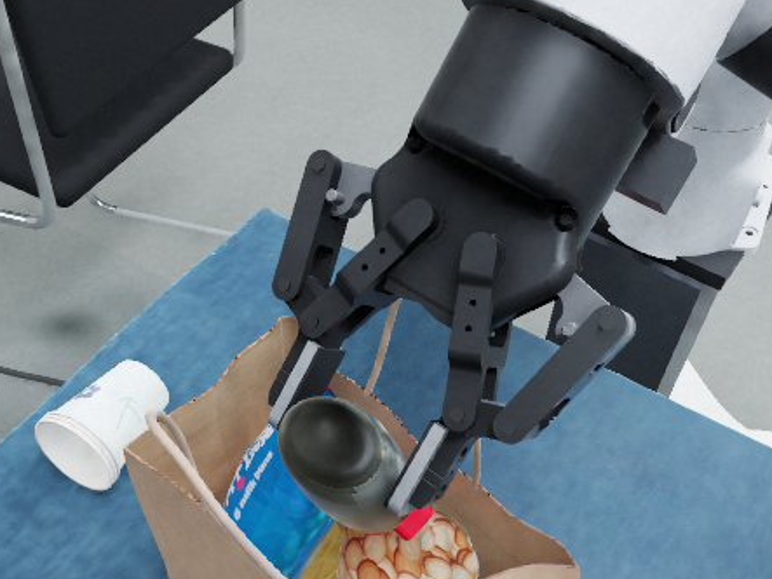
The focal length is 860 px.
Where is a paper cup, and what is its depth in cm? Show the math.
Location: (67, 438)
Opposite edges: (36, 422), (111, 485)
Size in pixels = √((111 − 36)² + (485 − 422)²) = 98 px
Actual size ≈ 7.4 cm
Depth = focal length × actual size ÷ size in pixels = 860 × 7.4 ÷ 98 = 64.9 cm
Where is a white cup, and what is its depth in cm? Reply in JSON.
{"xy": [122, 393], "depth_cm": 67.5}
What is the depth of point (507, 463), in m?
0.703
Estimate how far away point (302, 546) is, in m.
0.430
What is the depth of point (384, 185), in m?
0.315
